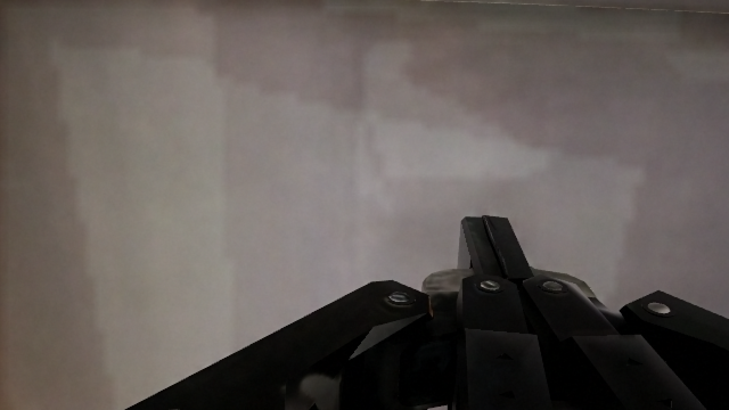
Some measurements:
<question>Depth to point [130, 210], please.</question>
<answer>Estimated at 33.5 cm.</answer>
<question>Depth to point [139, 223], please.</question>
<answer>Estimated at 33.6 cm.</answer>
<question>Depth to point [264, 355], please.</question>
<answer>Estimated at 9.9 cm.</answer>
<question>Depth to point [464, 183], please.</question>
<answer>Estimated at 23.2 cm.</answer>
